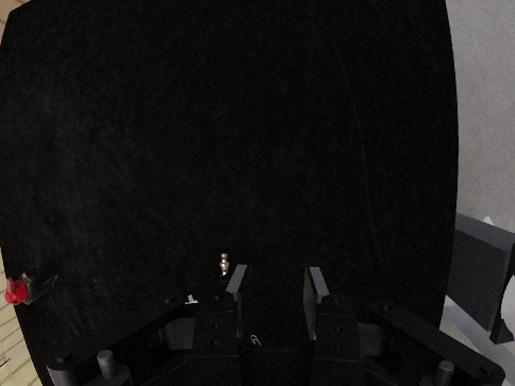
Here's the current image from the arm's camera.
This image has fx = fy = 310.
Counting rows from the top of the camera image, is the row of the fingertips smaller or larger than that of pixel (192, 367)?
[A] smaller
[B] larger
A

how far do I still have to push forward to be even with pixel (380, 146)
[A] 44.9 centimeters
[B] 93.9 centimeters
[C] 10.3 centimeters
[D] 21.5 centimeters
D

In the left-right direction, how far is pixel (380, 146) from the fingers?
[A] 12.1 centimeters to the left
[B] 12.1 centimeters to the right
B

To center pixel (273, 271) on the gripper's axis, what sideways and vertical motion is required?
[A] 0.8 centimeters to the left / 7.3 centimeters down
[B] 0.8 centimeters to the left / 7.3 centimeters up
A

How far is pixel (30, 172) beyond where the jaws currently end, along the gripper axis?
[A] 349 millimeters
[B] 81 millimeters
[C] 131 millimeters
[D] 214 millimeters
D

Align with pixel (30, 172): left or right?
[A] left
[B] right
A

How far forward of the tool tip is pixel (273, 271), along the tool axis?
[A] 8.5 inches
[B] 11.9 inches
A

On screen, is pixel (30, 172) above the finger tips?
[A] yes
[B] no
A

